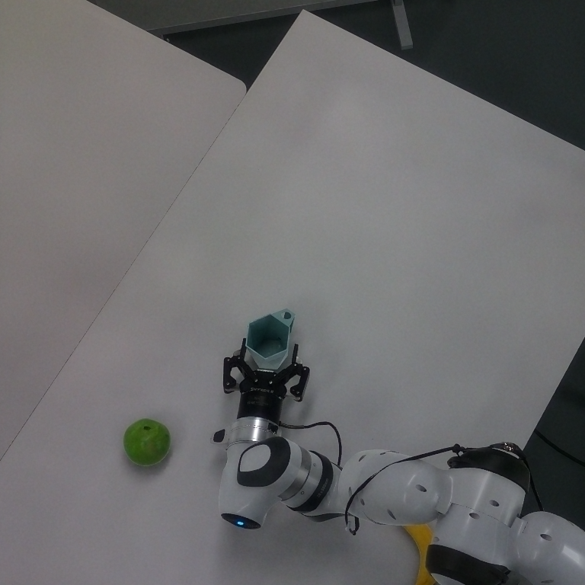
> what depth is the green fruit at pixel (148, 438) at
approx. 2.44 m
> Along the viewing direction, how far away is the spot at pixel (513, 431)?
approx. 2.52 m
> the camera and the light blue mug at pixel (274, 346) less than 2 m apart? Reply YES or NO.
NO
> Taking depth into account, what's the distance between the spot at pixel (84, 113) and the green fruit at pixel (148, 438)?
approx. 0.70 m
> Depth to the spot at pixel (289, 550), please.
approx. 2.45 m
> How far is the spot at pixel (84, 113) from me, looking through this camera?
approx. 2.75 m
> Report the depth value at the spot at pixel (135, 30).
approx. 2.82 m
